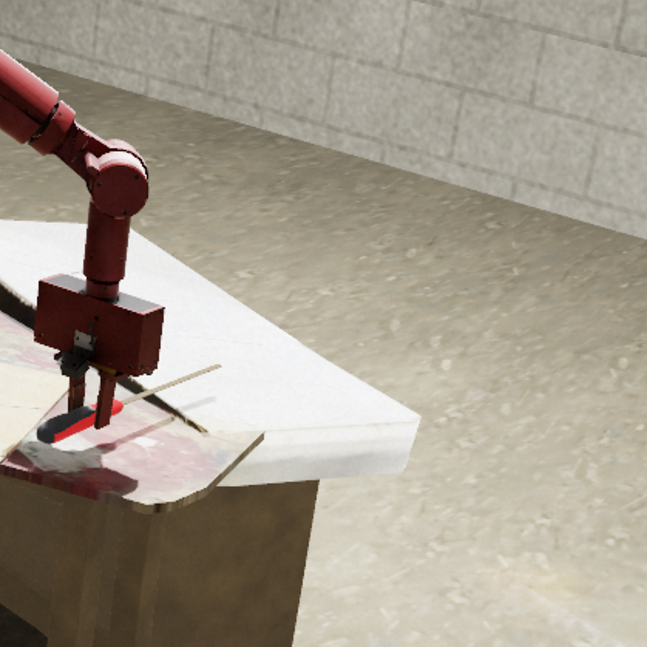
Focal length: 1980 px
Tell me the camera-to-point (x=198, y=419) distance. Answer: roughly 2.38 m
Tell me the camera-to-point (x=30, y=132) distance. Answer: roughly 2.05 m
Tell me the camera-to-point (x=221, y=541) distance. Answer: roughly 2.57 m
